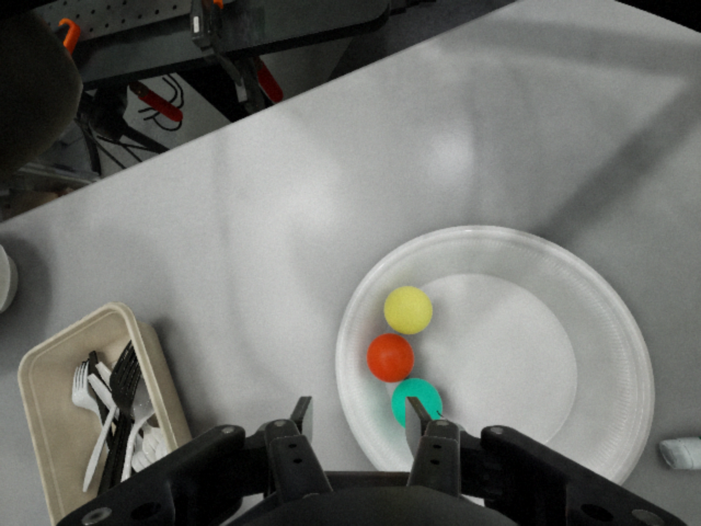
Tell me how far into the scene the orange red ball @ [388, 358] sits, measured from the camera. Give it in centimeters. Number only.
24.2

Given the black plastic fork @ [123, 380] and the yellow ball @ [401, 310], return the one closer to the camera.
yellow ball

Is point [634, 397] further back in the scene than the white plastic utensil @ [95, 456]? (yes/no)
No.

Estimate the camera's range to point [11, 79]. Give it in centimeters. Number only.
1.7

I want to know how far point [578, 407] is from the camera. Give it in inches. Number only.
9.3

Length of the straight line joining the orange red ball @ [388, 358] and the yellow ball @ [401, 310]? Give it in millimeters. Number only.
39

